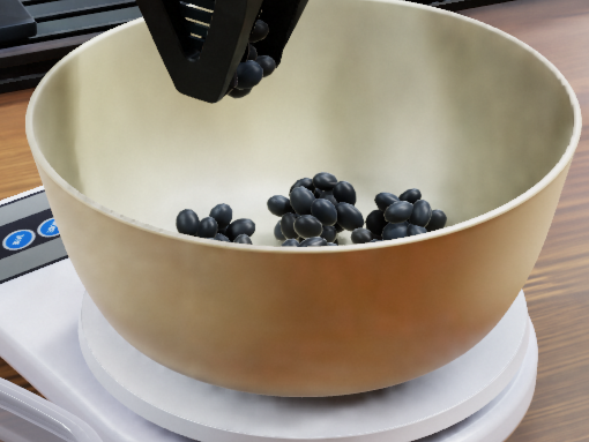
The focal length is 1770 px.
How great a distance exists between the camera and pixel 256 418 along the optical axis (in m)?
0.518

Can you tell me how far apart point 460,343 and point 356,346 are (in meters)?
0.038

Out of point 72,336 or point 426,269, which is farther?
point 72,336

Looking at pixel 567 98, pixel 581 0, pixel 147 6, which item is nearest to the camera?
pixel 147 6

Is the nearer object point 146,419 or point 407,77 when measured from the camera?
point 146,419

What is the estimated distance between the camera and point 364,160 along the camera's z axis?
621 millimetres

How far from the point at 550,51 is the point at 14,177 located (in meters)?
0.257

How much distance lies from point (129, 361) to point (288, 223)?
0.246 ft

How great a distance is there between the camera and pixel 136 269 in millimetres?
493

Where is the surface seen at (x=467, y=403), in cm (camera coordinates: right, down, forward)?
(5.1, 5.4, 52.7)

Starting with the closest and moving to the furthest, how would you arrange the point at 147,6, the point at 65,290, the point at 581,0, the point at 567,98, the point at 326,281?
the point at 326,281 < the point at 147,6 < the point at 567,98 < the point at 65,290 < the point at 581,0

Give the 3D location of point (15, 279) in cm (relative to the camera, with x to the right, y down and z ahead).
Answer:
(-9.5, 2.0, 60.6)

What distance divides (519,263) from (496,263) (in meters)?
0.015

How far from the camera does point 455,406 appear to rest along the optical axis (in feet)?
1.719

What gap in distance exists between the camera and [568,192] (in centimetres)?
70.3

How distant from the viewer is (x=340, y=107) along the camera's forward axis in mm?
621

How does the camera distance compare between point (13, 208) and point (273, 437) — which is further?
point (13, 208)

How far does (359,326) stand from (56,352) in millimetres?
123

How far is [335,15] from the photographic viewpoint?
0.611 m

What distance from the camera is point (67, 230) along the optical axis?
0.515 metres

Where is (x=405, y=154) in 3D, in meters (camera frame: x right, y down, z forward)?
(0.039, -0.023, 0.615)

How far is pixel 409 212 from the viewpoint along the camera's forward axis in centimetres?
56.4
